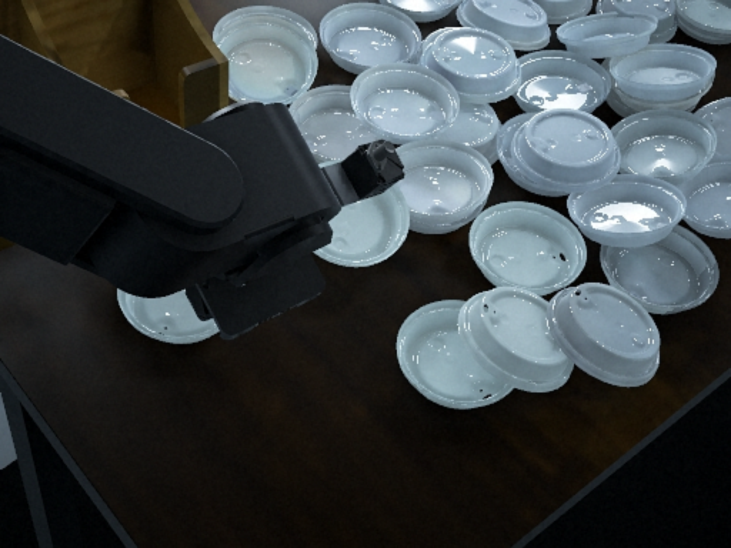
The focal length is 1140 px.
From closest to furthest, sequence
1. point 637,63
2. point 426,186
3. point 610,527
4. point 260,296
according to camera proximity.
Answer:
1. point 260,296
2. point 426,186
3. point 637,63
4. point 610,527

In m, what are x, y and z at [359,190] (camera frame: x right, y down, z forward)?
(-0.004, -0.048, 0.655)

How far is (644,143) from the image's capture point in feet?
3.190

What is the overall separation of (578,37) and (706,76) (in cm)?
15.1

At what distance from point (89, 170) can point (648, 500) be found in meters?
1.694

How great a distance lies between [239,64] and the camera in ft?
3.173

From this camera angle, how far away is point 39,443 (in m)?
1.250

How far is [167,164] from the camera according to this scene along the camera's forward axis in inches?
18.98

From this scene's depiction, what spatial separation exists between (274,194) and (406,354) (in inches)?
12.35

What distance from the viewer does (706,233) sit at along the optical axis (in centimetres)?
90.8

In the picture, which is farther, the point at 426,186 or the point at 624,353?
the point at 426,186

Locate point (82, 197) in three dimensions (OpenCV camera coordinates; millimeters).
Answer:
(-116, -31, 467)

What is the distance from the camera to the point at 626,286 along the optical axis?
87.3 centimetres

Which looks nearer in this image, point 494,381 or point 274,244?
point 274,244

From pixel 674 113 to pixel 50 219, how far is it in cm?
64.1

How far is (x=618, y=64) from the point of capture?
3.319 feet

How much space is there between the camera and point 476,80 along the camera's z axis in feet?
3.141
